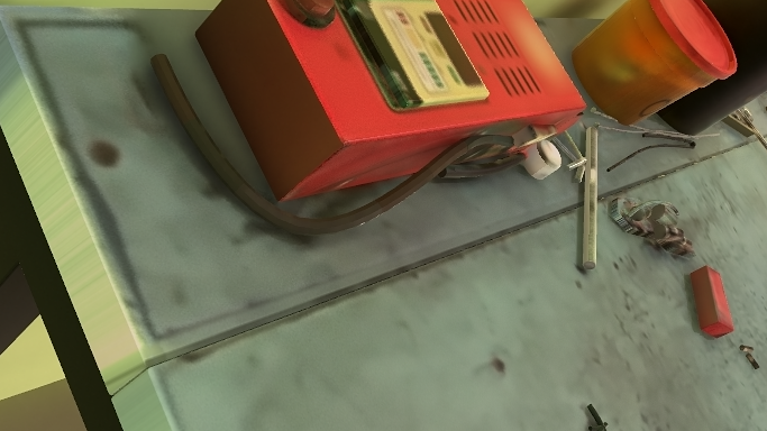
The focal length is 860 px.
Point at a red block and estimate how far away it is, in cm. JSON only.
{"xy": [713, 301], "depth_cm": 63.9}
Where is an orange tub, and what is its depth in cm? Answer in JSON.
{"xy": [635, 82], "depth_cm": 69.9}
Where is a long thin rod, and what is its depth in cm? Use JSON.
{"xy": [589, 217], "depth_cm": 60.2}
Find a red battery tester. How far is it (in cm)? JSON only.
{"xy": [280, 62], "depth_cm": 40.8}
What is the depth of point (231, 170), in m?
0.402
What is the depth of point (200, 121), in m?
0.406
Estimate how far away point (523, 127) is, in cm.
53.7
